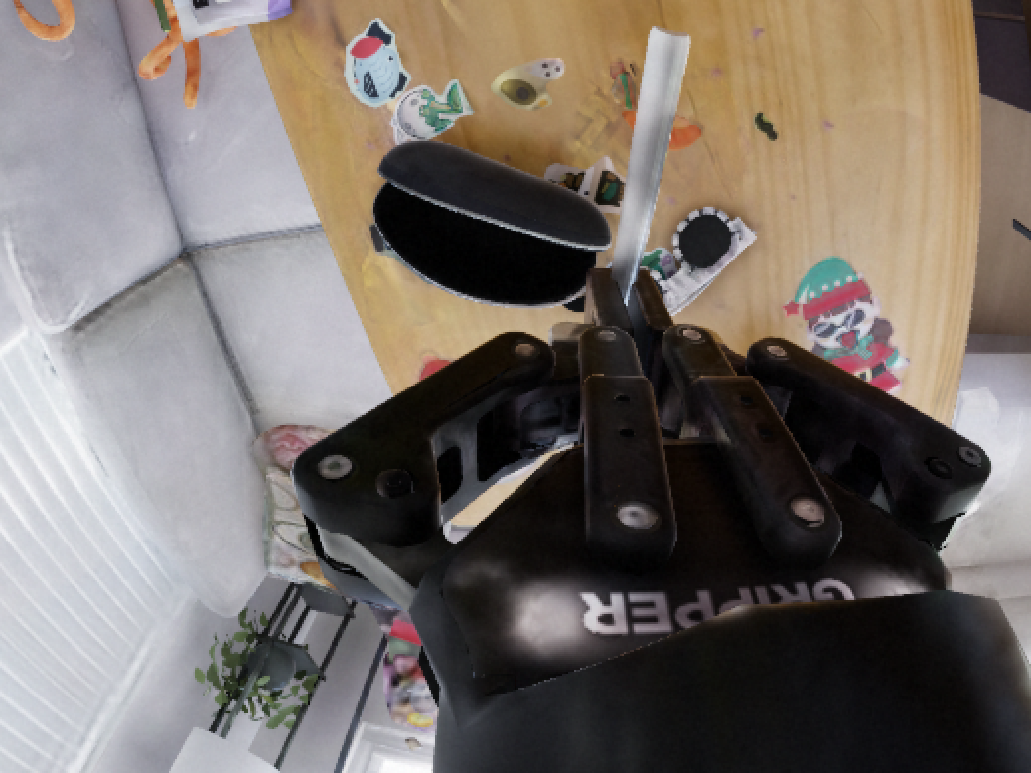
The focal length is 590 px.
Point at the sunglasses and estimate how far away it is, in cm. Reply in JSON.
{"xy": [704, 233], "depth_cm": 37.2}
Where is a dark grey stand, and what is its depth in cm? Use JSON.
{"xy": [302, 664], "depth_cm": 168.7}
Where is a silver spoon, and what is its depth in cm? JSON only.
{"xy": [664, 76], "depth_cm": 10.5}
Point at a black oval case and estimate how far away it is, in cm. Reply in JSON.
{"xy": [527, 223], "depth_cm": 33.2}
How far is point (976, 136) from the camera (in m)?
0.287
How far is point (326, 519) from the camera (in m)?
0.085
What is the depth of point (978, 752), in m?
0.024
